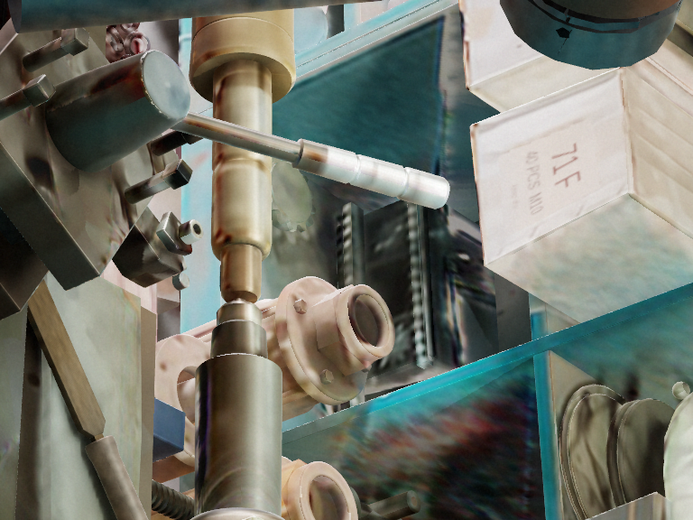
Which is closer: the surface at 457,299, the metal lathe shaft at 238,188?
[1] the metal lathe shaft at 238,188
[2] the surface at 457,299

1

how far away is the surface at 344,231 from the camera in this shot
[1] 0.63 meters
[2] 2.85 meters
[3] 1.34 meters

2

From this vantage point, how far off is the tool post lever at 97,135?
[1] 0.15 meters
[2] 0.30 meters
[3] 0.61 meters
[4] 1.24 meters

4

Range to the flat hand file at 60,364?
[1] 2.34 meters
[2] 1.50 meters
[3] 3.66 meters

2

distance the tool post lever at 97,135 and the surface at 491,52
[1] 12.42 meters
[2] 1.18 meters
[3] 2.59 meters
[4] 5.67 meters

2

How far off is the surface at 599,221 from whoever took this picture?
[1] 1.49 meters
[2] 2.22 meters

2

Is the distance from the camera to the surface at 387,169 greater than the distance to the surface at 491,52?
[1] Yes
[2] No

2

